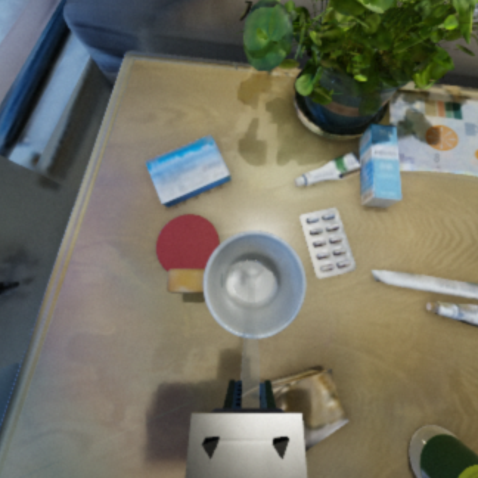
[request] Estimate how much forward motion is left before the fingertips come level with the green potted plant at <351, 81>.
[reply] about 10.8 centimetres
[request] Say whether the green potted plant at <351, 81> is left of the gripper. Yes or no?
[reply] no
